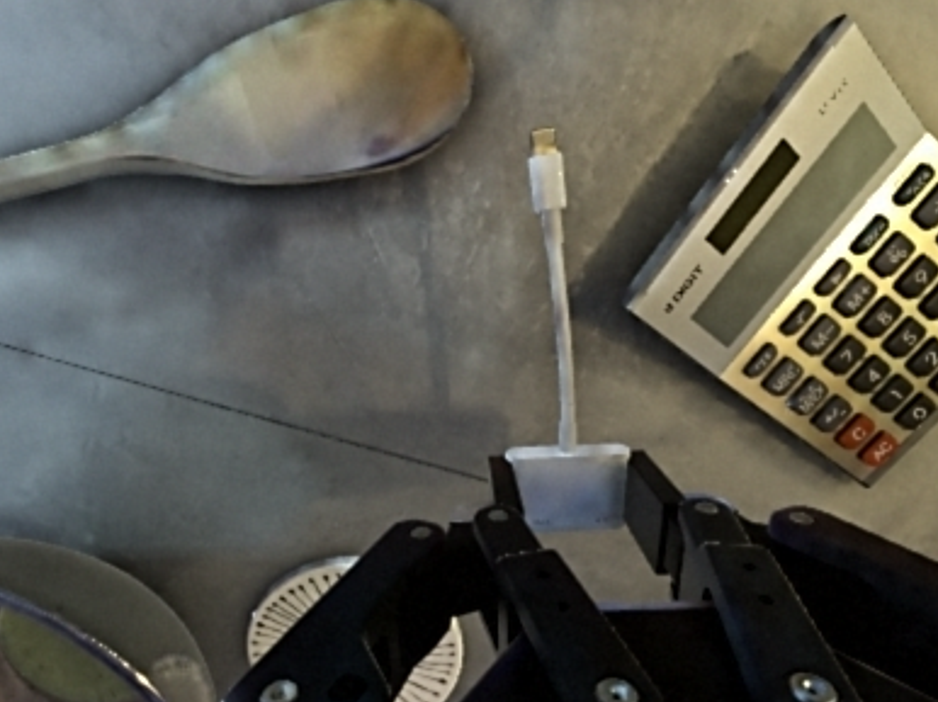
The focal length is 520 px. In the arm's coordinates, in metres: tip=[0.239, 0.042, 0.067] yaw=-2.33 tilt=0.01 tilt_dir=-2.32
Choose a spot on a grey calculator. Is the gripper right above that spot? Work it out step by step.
Grey calculator: pixel (871, 229)
Spot straight below the gripper: (538, 423)
Error right in the image ≈ 0.111 m
Error up in the image ≈ 0.071 m
Image right, in the arm's axes = (cos(yaw), sin(yaw)) = (cos(-2.33), sin(-2.33)) = (-0.688, -0.725)
Image up, in the arm's axes = (-sin(yaw), cos(yaw)) = (0.725, -0.688)
Move = error right × image right + error up × image up = 0.111 × (-0.688, -0.725) + 0.071 × (0.725, -0.688) = (-0.025, -0.129) m
New position = tip + move = (0.239, 0.042) + (-0.025, -0.129) = (0.214, -0.087) m
Length of the move = √((-0.025)² + (-0.129)²) = 0.131 m
Lined up (within 0.02 m)? 0.131 ≥ 0.02, so no
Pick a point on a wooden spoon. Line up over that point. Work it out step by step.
Wooden spoon: pixel (224, 127)
Spot straight below the gripper: (538, 423)
Error right in the image ≈ -0.107 m
Error up in the image ≈ 0.113 m
Image right, in the arm's axes = (cos(yaw), sin(yaw)) = (cos(-2.33), sin(-2.33)) = (-0.688, -0.725)
Image up, in the arm's axes = (-sin(yaw), cos(yaw)) = (0.725, -0.688)
Move = error right × image right + error up × image up = -0.107 × (-0.688, -0.725) + 0.113 × (0.725, -0.688) = (0.156, 0.000) m
New position = tip + move = (0.239, 0.042) + (0.156, 0.000) = (0.395, 0.042) m
Length of the move = √(0.156² + 0.000²) = 0.156 m
Lined up already (within 0.02 m)? 0.156 ≥ 0.02, so no
